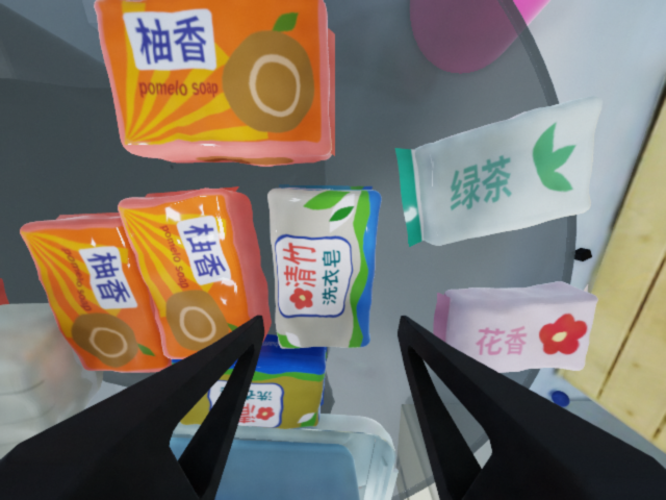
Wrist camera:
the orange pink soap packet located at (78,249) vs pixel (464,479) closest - Pixel (464,479).
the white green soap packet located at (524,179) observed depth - 11.0cm.
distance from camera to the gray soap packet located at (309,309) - 12.8cm.
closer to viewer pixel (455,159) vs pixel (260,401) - Pixel (455,159).
